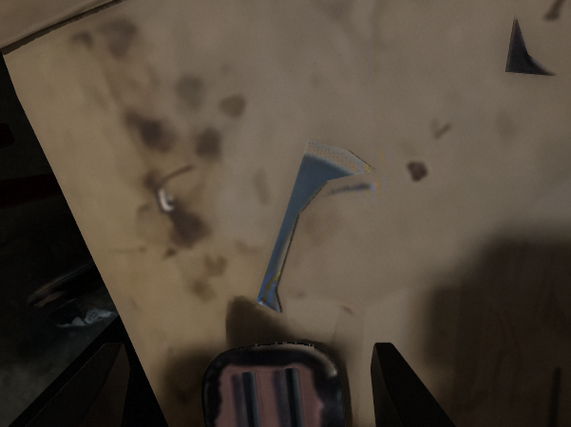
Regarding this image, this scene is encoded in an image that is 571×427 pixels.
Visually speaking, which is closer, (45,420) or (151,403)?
(45,420)

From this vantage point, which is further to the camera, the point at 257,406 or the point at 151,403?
the point at 151,403

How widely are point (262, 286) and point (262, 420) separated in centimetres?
4.3

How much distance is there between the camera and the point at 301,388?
0.165 metres

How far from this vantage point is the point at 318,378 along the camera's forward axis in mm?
164

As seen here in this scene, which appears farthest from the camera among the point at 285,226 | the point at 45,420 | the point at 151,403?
the point at 151,403

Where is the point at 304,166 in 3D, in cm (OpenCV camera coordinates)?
(0.6, -1.4, 16.1)

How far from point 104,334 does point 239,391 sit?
1.536 feet

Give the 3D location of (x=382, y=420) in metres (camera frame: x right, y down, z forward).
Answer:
(0.021, 0.045, 0.113)

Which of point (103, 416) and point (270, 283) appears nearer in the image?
point (103, 416)

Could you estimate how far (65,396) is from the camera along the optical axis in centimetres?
10.4

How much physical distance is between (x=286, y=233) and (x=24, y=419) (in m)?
0.355

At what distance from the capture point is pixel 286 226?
0.537ft

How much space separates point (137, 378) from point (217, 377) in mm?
410

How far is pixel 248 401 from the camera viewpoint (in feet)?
0.556

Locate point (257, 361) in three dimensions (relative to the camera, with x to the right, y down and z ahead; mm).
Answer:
(-9, 46, 164)

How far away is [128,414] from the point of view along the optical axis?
0.474 meters

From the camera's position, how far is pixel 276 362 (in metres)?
0.164

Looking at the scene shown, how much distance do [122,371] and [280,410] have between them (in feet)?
0.210

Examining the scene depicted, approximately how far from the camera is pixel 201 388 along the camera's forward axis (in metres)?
0.167

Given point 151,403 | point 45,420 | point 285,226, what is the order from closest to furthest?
point 45,420, point 285,226, point 151,403

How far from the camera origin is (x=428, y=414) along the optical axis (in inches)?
3.95
